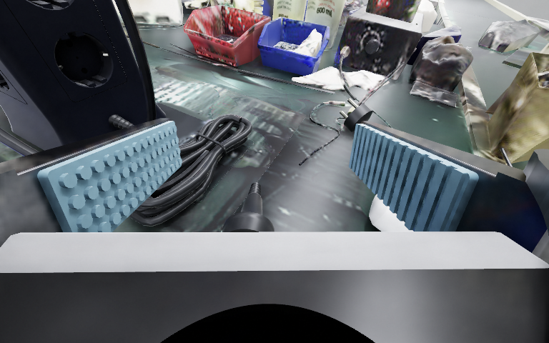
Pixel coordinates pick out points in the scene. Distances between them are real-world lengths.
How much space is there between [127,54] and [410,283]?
0.240 meters

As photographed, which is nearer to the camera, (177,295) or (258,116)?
(177,295)

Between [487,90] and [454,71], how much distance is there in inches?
8.04

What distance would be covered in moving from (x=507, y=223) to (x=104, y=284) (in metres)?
0.060

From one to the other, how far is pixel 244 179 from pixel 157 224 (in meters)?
0.075

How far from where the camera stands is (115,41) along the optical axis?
0.551ft

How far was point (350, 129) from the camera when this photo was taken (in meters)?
0.244

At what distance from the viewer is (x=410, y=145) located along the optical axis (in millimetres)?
63

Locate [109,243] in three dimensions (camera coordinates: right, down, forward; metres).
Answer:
(-0.017, 0.007, 0.021)

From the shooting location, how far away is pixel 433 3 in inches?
51.91

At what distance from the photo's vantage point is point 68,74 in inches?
6.24

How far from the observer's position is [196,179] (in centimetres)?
15.9

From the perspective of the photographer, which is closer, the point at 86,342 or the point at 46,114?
the point at 86,342

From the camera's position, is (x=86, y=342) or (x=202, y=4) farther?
(x=202, y=4)

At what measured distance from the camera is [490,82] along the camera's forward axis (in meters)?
0.493

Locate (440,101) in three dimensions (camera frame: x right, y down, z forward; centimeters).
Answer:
(26.8, -11.2, 33.6)

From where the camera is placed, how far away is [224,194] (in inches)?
6.87
